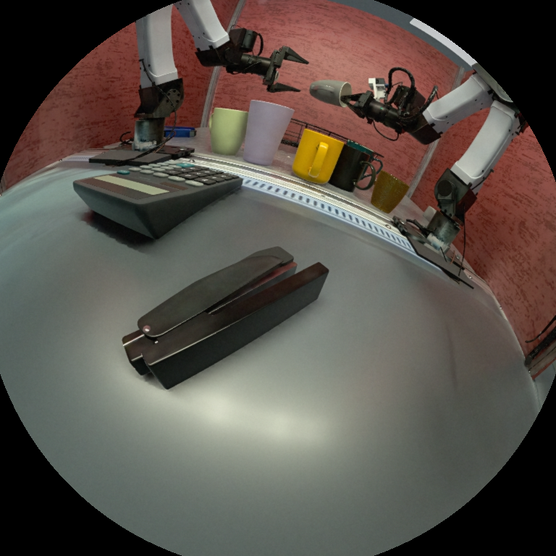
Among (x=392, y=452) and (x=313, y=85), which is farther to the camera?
(x=313, y=85)

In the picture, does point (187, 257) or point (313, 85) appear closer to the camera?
point (187, 257)

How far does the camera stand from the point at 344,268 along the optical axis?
16.9 centimetres

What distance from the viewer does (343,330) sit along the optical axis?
120 millimetres

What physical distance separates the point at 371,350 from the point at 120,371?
139 mm

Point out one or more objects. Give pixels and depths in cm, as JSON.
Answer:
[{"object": "pale green cup", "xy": [229, 120], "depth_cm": 30.4}, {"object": "white cup", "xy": [318, 87], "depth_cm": 34.6}, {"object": "purple cup", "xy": [267, 115], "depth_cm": 27.7}, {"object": "black stapler", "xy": [213, 334], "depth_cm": 7.0}, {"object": "calculator", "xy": [168, 192], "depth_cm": 12.6}, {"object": "yellow cup", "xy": [317, 168], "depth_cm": 29.6}]

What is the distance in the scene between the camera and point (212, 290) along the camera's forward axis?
91 mm

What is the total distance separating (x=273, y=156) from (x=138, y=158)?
25.4 cm

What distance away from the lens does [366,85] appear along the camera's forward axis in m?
0.59

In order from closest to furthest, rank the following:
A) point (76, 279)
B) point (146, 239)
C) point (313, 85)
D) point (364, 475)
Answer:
1. point (364, 475)
2. point (76, 279)
3. point (146, 239)
4. point (313, 85)

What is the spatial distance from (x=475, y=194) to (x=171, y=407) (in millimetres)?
498

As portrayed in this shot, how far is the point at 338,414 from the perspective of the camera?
0.264ft

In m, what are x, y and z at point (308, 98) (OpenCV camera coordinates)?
(0.147, -0.879, 0.707)

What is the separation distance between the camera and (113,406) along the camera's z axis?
0.05 metres

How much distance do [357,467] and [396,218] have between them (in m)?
0.38

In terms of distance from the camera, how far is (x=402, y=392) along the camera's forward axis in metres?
0.10

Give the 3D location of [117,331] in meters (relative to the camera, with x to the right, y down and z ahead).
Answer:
(-0.081, 0.027, 0.078)

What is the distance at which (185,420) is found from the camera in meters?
0.06
